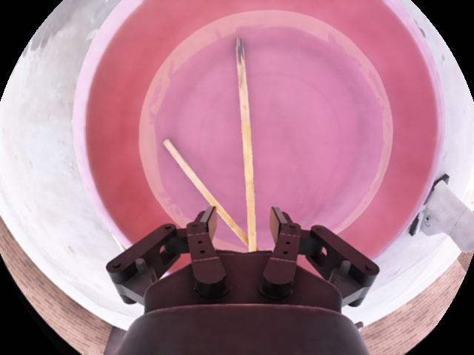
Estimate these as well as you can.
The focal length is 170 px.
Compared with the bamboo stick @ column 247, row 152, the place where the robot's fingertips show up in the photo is lower.
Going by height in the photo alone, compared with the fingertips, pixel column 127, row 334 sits lower.
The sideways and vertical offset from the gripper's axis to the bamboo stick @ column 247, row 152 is 5mm to the right and 56mm up.
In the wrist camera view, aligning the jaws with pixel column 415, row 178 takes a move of 263mm to the right and 34mm up.
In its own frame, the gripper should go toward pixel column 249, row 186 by 8mm to the right and 16mm up.
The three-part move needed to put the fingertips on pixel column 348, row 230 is 202mm to the right, 84mm down and 105mm forward.
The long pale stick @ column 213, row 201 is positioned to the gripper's left.
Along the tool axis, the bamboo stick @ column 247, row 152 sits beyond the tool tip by 58mm.
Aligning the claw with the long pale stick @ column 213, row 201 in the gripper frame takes 42mm to the left and 15mm down.
